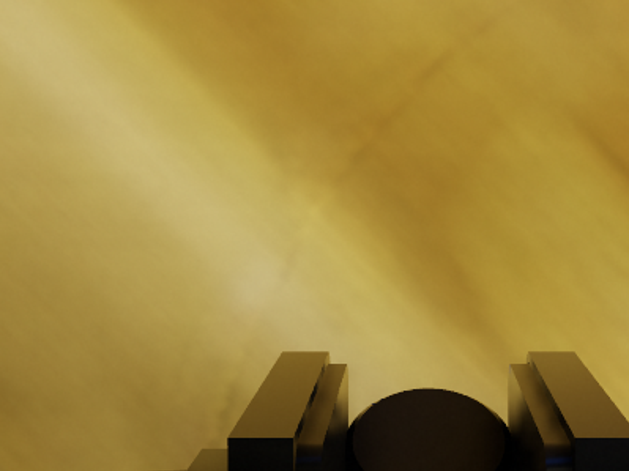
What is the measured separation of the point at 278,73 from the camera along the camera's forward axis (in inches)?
6.85

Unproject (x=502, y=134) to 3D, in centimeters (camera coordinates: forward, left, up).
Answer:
(17.2, -2.8, 1.5)

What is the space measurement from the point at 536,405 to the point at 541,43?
78 millimetres

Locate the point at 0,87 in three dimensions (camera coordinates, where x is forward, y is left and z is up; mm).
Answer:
(180, 47, 22)

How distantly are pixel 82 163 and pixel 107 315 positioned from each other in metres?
0.03

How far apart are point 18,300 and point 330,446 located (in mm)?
100

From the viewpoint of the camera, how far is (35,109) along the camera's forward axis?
0.18 metres

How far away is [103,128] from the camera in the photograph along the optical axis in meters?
0.18

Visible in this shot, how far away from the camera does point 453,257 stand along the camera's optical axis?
0.584 ft

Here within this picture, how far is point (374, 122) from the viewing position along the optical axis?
0.571ft

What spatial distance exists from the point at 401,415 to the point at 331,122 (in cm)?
6.2

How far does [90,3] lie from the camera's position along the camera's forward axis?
6.88 inches

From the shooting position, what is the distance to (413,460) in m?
0.12

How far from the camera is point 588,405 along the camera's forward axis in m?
0.10

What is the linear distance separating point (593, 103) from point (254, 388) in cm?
6.9

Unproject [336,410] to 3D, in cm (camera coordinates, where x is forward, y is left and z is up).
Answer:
(10.9, -0.2, -1.6)

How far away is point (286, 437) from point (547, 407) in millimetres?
27

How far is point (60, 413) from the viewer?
19.2 cm
